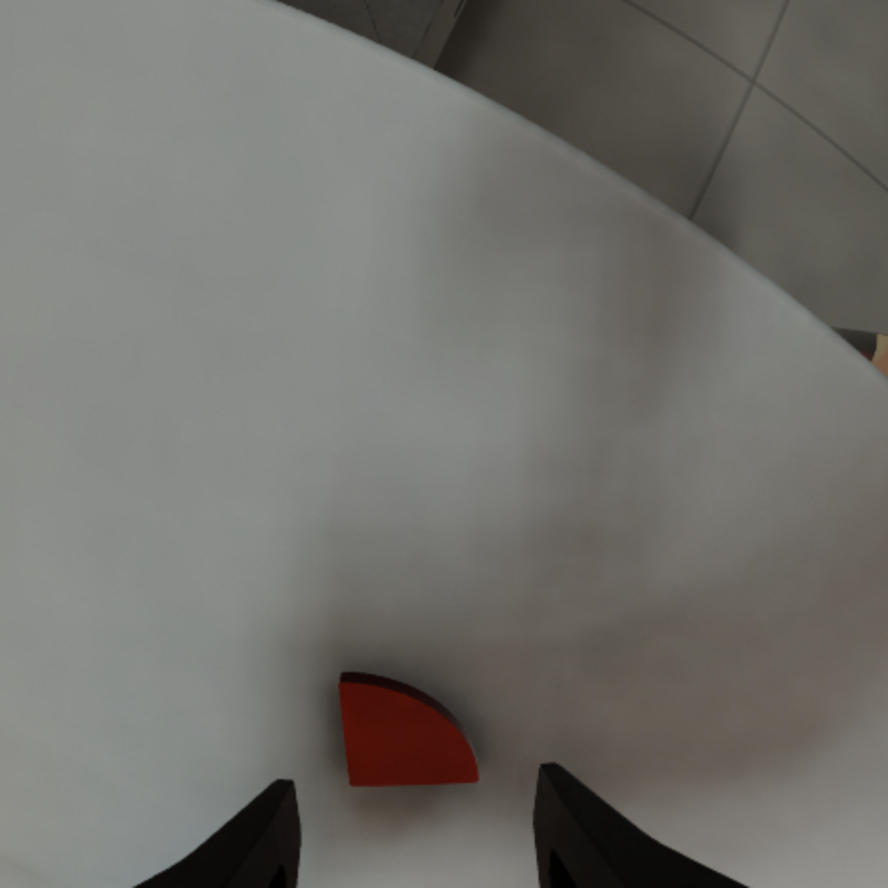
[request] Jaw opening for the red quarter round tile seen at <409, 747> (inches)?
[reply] 0.8 in
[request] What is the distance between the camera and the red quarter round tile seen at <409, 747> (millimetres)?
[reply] 114 mm
